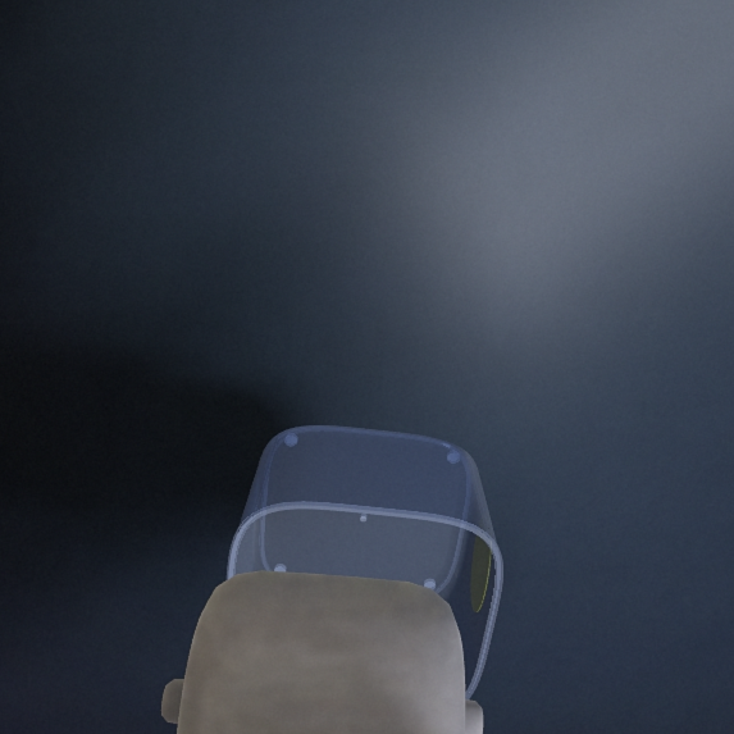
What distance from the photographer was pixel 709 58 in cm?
13.3

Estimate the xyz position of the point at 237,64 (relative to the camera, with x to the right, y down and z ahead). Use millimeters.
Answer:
(-21, -49, 135)

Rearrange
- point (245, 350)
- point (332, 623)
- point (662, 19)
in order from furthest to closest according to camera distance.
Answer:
point (245, 350) > point (662, 19) > point (332, 623)

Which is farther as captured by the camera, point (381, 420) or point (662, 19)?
point (381, 420)

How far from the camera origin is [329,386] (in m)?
0.160

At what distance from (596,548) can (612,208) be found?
0.240 feet

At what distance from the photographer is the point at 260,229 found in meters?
0.147

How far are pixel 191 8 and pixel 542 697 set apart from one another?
0.162m

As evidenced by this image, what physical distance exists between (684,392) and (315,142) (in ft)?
0.275

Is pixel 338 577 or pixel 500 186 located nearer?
pixel 338 577

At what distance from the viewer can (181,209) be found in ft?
0.478

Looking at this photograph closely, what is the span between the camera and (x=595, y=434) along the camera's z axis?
163 millimetres

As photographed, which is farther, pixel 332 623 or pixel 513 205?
pixel 513 205

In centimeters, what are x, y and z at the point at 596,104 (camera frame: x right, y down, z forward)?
(3.8, -4.3, 13.7)

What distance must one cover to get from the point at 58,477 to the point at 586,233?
11.4 centimetres

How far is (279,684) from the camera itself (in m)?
0.089

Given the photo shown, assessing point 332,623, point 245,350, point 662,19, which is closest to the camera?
point 332,623

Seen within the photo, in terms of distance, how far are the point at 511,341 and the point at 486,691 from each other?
89mm

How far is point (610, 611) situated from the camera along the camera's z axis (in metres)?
0.182

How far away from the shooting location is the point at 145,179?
14.4 cm

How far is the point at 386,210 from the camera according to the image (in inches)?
5.71

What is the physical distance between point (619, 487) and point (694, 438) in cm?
1.8

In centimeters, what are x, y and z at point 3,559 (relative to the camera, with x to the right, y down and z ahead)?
(-7.8, 4.1, 17.9)
